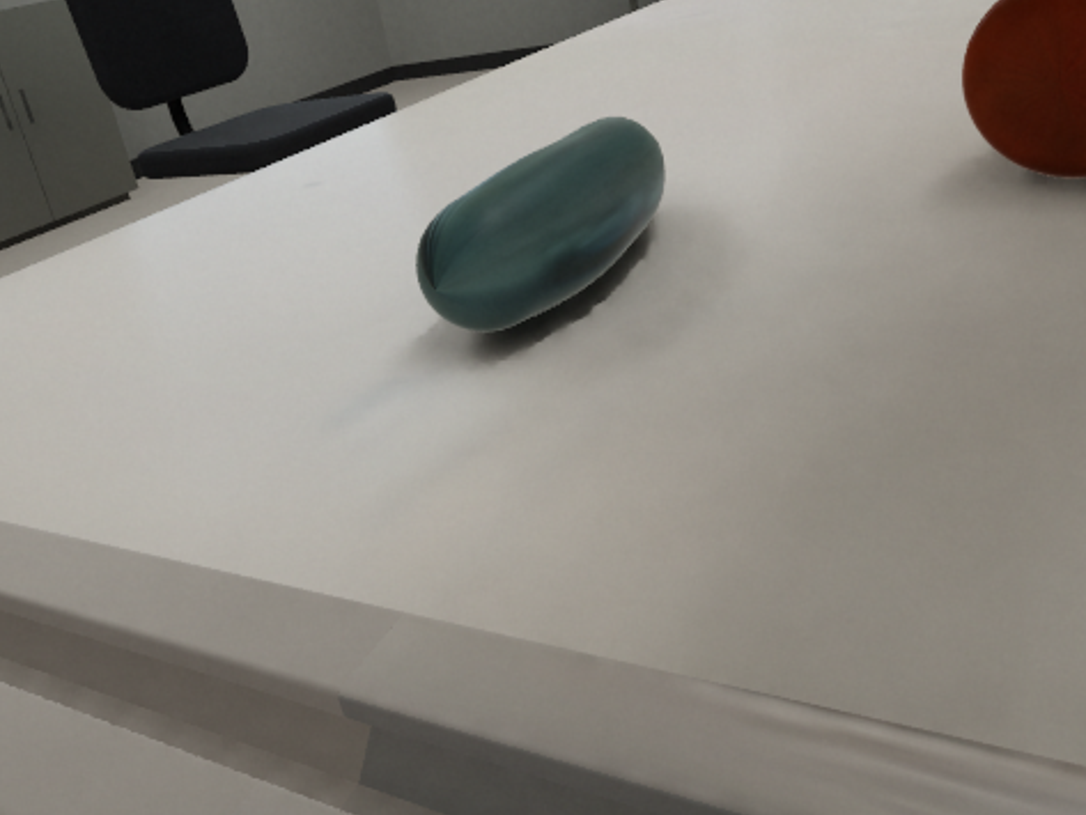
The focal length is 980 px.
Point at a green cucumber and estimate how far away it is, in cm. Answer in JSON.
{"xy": [536, 233], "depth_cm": 13.7}
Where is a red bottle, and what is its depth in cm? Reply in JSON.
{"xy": [1068, 109], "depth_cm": 15.3}
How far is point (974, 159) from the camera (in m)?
0.179
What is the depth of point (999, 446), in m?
0.095
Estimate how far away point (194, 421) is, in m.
0.141
